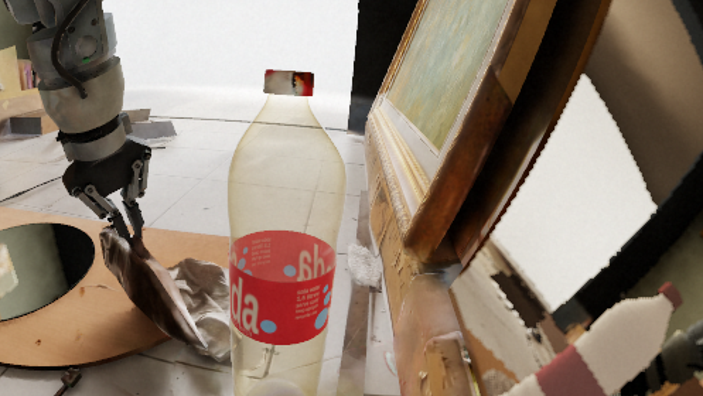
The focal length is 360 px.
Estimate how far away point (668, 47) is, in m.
0.15
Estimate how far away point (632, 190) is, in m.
0.17
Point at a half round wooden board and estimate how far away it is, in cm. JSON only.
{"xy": [77, 317], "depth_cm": 39.7}
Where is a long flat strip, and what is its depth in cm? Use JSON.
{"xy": [355, 341], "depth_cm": 43.2}
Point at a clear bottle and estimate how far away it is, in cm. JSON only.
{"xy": [287, 248], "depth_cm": 22.8}
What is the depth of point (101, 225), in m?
0.64
